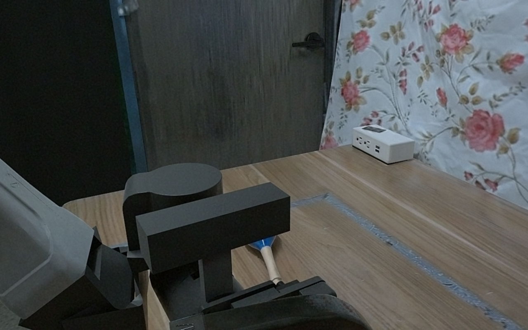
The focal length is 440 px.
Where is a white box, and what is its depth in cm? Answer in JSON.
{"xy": [385, 147], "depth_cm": 95.0}
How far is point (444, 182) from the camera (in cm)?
86.5
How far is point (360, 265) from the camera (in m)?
0.625
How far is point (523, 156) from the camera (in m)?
0.753
